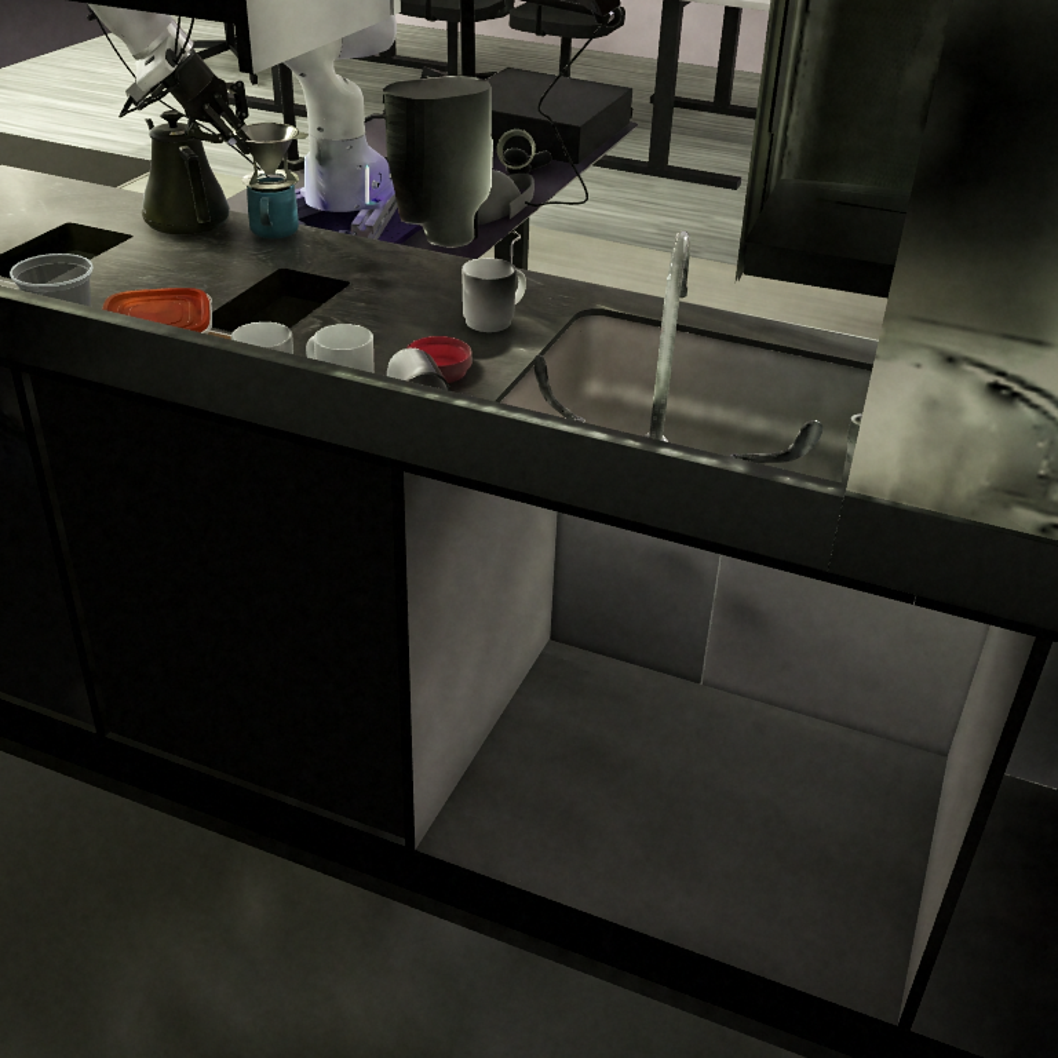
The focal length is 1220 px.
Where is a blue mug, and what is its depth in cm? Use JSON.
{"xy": [277, 210], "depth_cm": 209.4}
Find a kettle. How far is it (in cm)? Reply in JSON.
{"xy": [167, 194], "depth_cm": 209.6}
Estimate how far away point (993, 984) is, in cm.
181.3
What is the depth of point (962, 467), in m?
1.264
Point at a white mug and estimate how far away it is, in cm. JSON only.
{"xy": [500, 298], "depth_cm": 182.1}
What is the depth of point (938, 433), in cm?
125.4
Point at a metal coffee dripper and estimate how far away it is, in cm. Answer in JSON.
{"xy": [270, 146], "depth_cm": 203.8}
